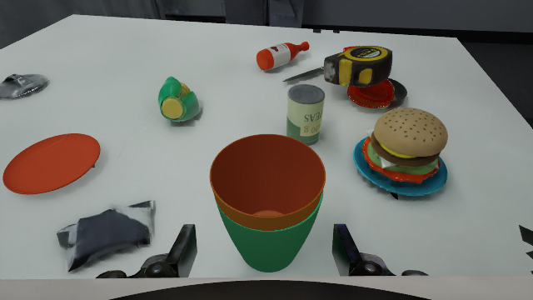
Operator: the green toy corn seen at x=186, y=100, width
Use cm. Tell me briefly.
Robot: The breadth of the green toy corn seen at x=186, y=100 is about 5.5 centimetres.
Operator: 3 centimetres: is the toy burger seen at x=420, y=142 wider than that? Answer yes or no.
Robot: yes
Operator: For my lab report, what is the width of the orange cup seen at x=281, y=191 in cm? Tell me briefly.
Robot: In reality, the orange cup seen at x=281, y=191 is 7.8 centimetres wide.
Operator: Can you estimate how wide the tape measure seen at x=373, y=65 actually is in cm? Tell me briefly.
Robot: To grasp the tape measure seen at x=373, y=65, the gripper must open about 9.1 centimetres.
